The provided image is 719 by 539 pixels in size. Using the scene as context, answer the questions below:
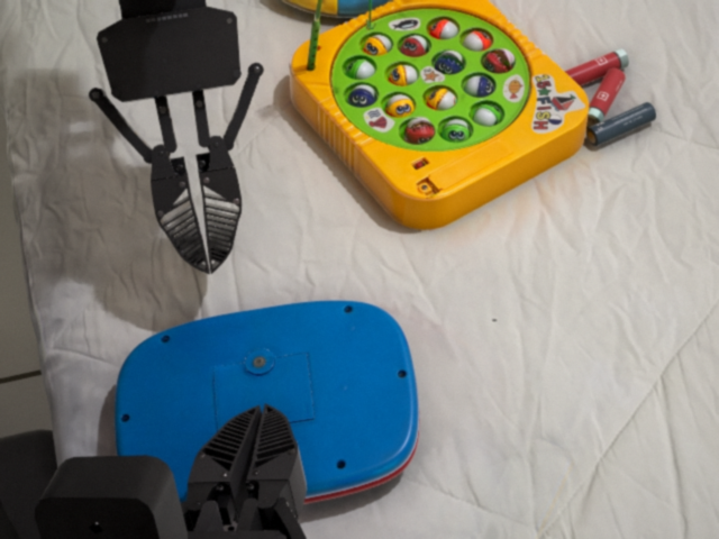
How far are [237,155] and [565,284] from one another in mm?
245

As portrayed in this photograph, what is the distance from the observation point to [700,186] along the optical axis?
882 mm

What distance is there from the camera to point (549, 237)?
859mm

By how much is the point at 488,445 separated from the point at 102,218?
309 mm

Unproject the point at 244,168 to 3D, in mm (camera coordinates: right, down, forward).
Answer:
(-79, -69, 903)

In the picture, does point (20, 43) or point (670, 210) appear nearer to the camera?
point (670, 210)

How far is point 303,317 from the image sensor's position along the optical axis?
79.0 cm

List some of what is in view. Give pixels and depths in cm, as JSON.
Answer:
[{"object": "yellow fishing game", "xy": [533, 146], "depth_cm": 86.6}, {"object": "toy fish", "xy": [475, 88], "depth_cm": 89.9}, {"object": "red battery", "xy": [612, 61], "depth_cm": 93.4}, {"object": "dark blue battery", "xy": [618, 122], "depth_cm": 89.8}]

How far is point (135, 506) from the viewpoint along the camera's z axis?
19.30 inches

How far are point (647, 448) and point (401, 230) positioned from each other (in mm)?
216

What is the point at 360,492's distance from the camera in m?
0.76

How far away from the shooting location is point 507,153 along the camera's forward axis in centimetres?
86.3

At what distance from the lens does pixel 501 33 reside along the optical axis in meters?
0.93

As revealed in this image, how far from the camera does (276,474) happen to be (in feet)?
2.15

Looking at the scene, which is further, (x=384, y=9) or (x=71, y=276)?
(x=384, y=9)

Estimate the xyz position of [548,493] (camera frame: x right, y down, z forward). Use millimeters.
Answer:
(108, 128, 750)

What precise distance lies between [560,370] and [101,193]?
33.6cm

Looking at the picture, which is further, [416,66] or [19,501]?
[19,501]
